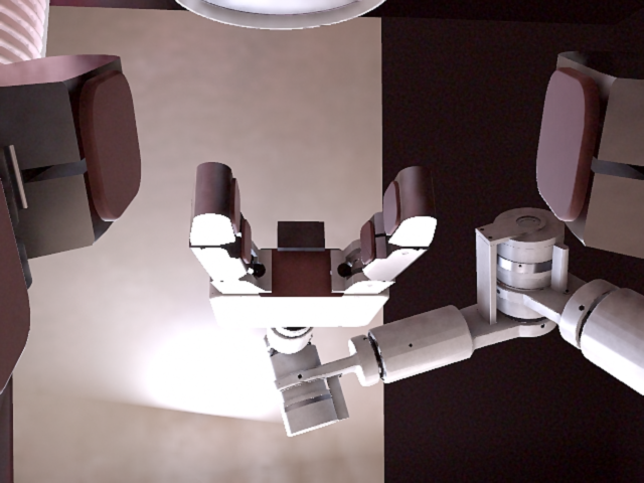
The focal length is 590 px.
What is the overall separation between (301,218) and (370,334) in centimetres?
25.1

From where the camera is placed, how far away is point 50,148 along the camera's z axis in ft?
0.361

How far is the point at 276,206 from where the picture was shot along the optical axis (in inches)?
36.99

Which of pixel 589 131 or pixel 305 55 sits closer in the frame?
pixel 589 131

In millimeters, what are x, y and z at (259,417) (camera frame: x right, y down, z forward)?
(-100, 280, 937)

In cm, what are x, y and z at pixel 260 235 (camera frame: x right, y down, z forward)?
(-9.9, -0.9, 93.6)

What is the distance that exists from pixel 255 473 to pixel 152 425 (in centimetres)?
18.0

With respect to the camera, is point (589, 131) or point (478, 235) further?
point (478, 235)

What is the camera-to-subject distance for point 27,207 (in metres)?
0.111

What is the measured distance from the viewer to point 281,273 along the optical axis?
1.615 ft

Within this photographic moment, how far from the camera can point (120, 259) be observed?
35.68 inches

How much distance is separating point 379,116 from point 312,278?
53.5 centimetres

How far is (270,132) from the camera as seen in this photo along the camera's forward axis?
36.92 inches

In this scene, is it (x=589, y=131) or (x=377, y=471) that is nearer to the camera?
(x=589, y=131)

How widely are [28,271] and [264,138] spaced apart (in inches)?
33.36

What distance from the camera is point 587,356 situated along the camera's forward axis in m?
0.660

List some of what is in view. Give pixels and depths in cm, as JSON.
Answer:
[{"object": "stacked paper buckets", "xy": [302, 19], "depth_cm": 39.1}]

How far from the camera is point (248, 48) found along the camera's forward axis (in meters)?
0.932
